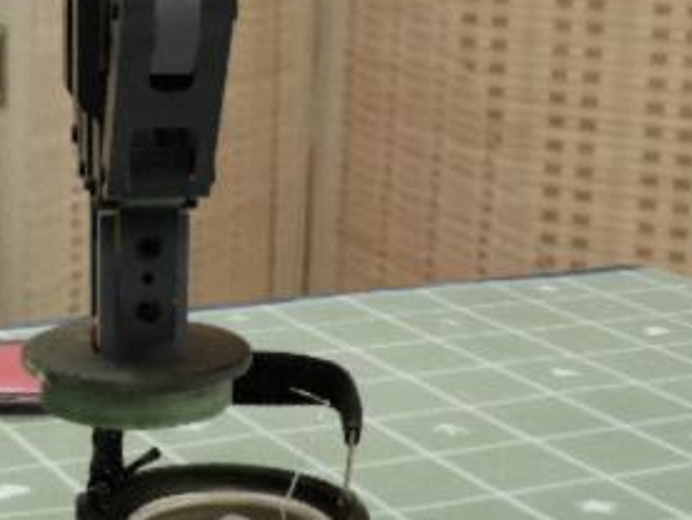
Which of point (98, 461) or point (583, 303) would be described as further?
point (583, 303)

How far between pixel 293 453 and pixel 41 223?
352 millimetres

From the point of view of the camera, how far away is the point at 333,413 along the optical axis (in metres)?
0.776

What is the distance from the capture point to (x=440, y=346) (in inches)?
35.27

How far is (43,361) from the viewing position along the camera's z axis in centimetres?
44.5

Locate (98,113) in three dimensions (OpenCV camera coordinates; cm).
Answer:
(-5.8, -3.4, 42.2)

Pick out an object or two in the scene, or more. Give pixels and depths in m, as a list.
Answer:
- black kettle lid (78, 391): 0.442 m

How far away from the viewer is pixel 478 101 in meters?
1.315

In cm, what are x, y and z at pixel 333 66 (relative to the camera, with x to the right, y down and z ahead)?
(-0.9, -14.7, 136.1)

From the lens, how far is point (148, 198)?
41.5 centimetres

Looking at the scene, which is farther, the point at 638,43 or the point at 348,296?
the point at 638,43

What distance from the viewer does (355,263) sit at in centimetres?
138.7

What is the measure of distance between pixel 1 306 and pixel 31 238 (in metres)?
0.044

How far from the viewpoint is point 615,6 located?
49.35 inches

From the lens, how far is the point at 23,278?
99.9 centimetres

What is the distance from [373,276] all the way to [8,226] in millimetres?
454

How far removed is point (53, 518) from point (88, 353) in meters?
0.202

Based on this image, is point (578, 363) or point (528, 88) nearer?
point (578, 363)
